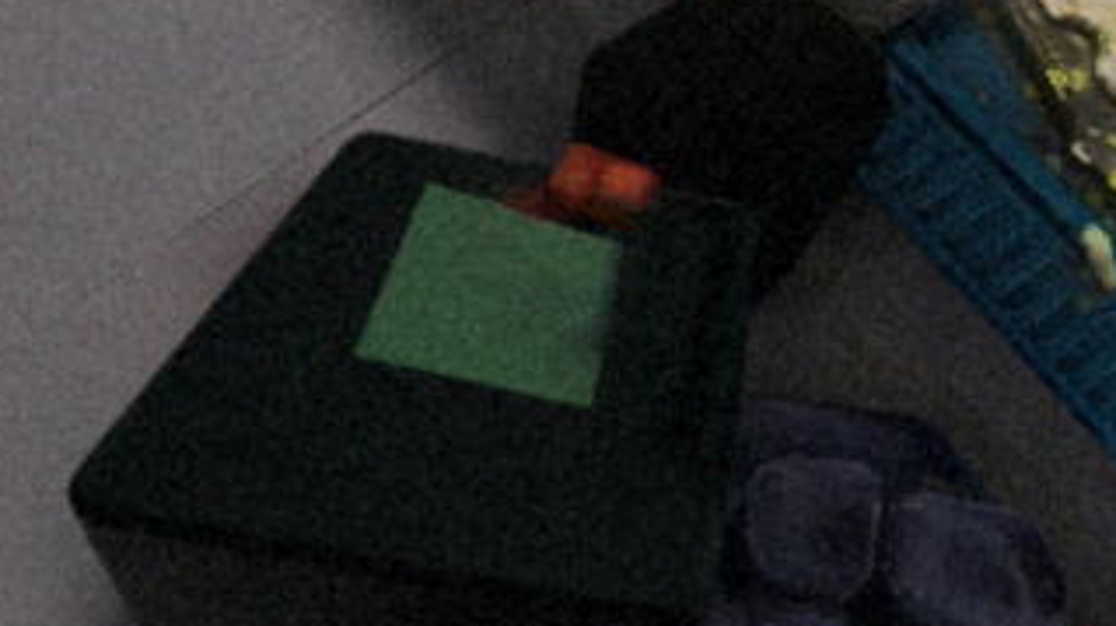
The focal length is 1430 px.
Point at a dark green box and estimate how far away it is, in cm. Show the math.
Pixel: (418, 347)
Endpoints: (150, 378), (730, 451)
Size in pixels = √((730 - 150)² + (451 - 378)²) = 585 px
Physical size ≈ 8.0 cm
Depth = focal length · physical size / size in pixels = 1430 · 8.0 / 585 = 19.6 cm
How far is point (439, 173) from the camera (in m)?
0.220
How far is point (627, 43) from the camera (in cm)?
24.6
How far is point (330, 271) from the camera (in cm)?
20.9
